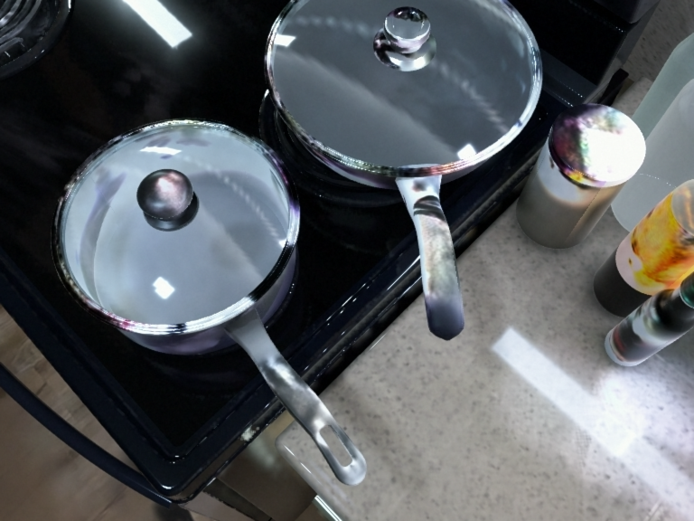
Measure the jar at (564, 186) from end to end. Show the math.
Actual span ≈ 15.3 cm
Edge pixels: (527, 235), (621, 112)
Span in pixels = √((621 - 527)² + (235 - 112)²) = 155 px
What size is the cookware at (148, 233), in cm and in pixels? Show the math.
Actual span ≈ 19.8 cm
Edge pixels: (52, 257), (298, 196)
Span in pixels = √((298 - 52)² + (257 - 196)²) = 253 px
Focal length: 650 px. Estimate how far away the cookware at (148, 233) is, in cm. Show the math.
Depth = focal length · actual span / span in pixels = 650 · 19.8 / 253 = 50.9 cm
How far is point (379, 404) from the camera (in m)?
0.613
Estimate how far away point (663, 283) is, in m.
0.563
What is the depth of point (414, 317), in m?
0.650
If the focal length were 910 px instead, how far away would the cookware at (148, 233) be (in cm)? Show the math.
Depth = focal length · actual span / span in pixels = 910 · 19.8 / 253 = 71.2 cm
